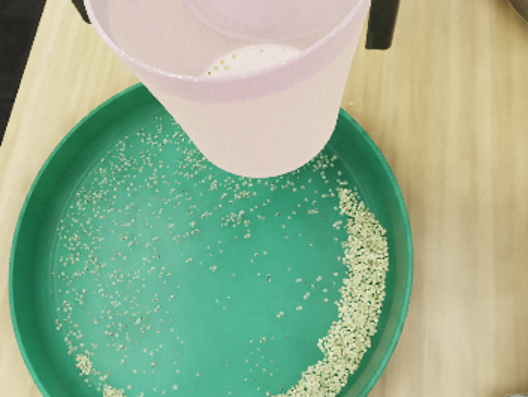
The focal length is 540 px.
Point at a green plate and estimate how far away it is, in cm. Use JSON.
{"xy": [292, 280], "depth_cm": 25.2}
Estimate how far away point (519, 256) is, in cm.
24.0
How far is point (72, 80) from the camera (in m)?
0.319
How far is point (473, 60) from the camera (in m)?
0.278
